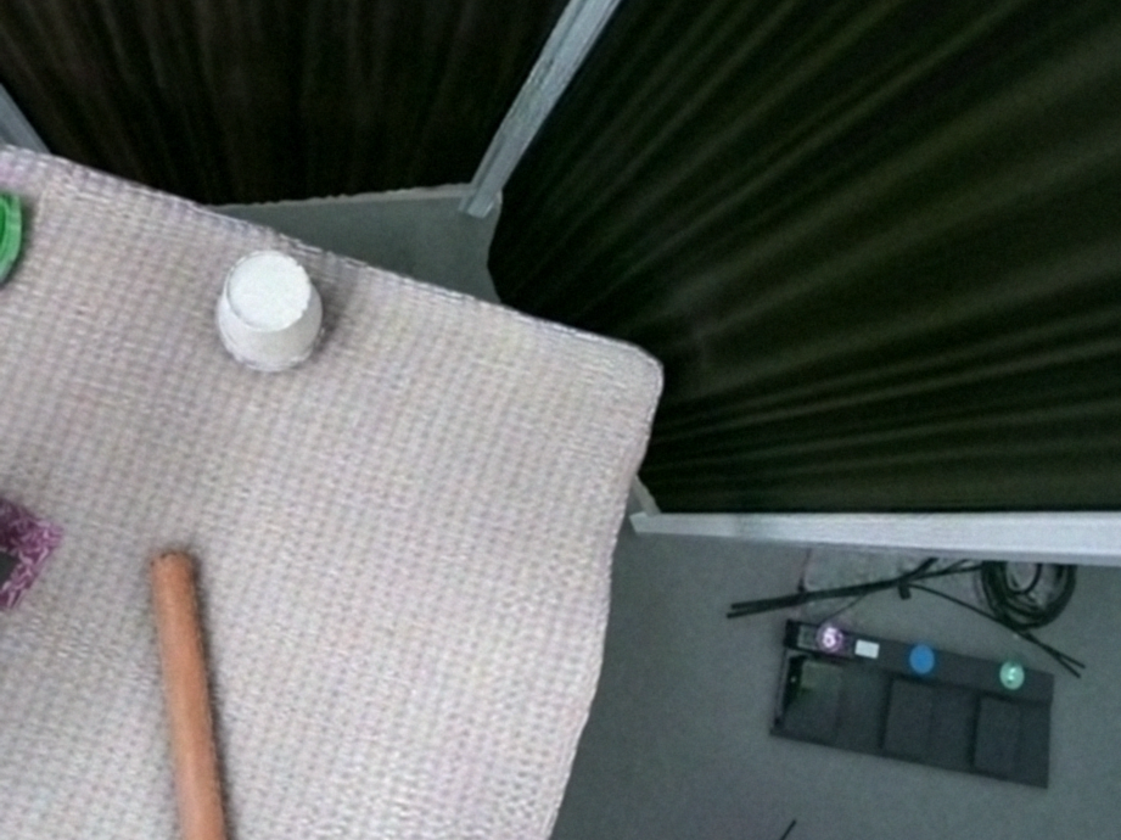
depth order the black rectangular panel @ (x=811, y=700) vs the brown stick - farther ... the black rectangular panel
the black rectangular panel @ (x=811, y=700) width estimate ... 159mm
